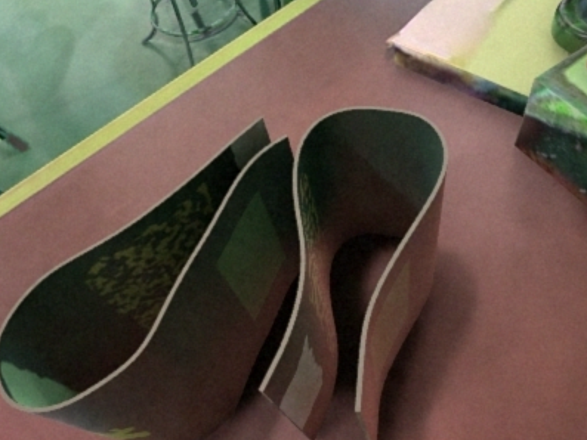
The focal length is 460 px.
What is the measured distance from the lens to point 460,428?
0.393ft

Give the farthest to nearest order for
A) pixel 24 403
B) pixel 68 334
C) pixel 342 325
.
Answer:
1. pixel 342 325
2. pixel 68 334
3. pixel 24 403

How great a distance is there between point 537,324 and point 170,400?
10.6 cm

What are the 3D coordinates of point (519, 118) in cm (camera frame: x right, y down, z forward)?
(8.9, -3.9, 18.0)

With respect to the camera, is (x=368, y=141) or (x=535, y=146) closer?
(x=368, y=141)

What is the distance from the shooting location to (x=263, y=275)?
0.136 meters

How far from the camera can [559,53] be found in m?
0.181

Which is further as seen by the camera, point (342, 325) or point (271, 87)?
point (271, 87)

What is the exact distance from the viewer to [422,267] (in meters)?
0.117

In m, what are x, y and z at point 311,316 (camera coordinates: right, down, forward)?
(0.004, 0.022, 0.100)

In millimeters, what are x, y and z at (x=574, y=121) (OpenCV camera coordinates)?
(87, -30, 141)

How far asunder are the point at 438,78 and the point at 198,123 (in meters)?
0.105

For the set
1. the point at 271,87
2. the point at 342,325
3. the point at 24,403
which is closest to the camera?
the point at 24,403

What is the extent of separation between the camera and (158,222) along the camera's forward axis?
0.116 metres

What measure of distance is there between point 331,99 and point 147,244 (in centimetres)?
11.9

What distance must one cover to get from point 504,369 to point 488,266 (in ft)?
0.114

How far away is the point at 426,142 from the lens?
0.381 ft

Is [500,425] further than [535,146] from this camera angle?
No

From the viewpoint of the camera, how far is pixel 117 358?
0.444 feet

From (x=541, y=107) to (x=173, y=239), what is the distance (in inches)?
4.85

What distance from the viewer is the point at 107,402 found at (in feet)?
0.307

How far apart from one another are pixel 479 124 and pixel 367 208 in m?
0.067

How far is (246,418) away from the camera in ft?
0.440
